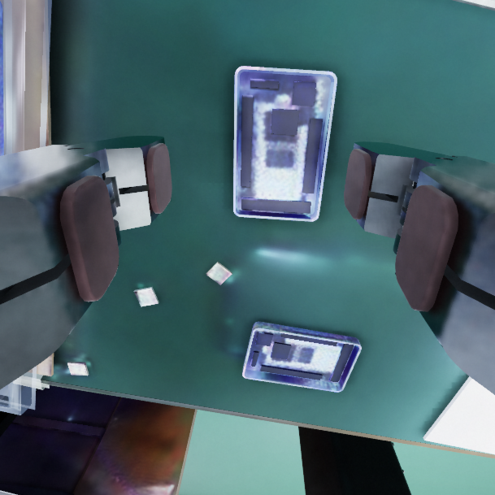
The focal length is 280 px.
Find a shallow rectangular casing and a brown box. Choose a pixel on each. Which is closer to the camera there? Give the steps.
Shallow rectangular casing: at (311, 357), depth ~ 26.5 cm
Brown box: at (123, 460), depth ~ 75.2 cm
Depths: 26.5 < 75.2
Closer to the camera: shallow rectangular casing
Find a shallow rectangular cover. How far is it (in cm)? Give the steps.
Location: (288, 140)
Opposite edges: (277, 219), (286, 69)
Apparent span = sqrt((286 - 277)**2 + (219 - 69)**2) = 150 px
Real span ~ 10.2 cm
Distance from the camera = focal length * real span / apparent span = 280 * 10.2 / 150 = 19.0 cm
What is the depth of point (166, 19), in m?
0.170
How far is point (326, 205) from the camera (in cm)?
21.1
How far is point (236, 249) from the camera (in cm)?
22.7
